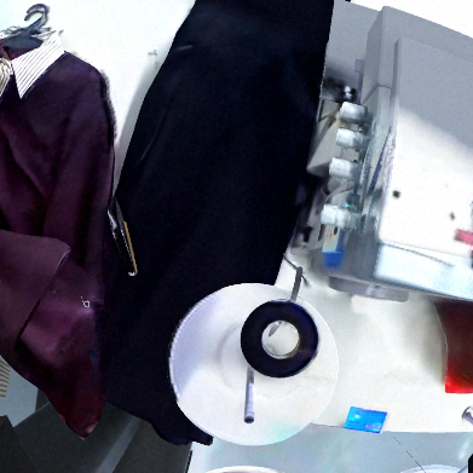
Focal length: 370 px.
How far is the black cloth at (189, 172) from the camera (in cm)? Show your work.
True size ≈ 26.0 cm
Endpoints: (126, 152), (301, 207)
Size in pixels = √((301 − 126)² + (207 − 152)²) = 183 px
Distance from the camera = focal length × true size ÷ size in pixels = 370 × 26.0 ÷ 183 = 52.6 cm
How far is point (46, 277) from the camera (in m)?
0.357
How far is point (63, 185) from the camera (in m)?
0.503
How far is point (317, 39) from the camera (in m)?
0.538
